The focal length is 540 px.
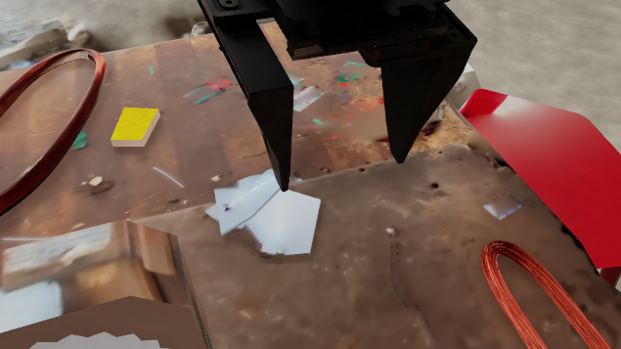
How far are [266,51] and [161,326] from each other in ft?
0.48

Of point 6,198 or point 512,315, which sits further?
point 6,198

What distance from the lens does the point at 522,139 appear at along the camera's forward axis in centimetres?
103.1

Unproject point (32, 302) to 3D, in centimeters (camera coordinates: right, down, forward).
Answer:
(-12.6, 5.8, 25.0)

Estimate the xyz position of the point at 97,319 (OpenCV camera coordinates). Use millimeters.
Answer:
(-99, 67, 253)

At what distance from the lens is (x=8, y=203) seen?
48.1 centimetres

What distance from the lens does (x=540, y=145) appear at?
101.6 cm

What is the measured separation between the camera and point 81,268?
262 millimetres

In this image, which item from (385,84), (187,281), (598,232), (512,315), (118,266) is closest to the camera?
(118,266)

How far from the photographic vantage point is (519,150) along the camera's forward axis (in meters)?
1.01

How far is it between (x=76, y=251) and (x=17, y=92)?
418 mm

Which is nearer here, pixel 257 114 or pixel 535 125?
pixel 257 114

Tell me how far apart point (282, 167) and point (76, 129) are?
35.2 cm

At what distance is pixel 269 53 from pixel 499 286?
24.9 centimetres

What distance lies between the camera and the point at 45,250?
272mm

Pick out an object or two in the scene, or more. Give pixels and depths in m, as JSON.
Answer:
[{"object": "small yellow block", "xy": [124, 132], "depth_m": 0.546}, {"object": "white scrap", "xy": [231, 206], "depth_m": 0.467}]

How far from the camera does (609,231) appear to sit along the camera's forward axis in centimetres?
85.5

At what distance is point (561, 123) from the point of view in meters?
1.06
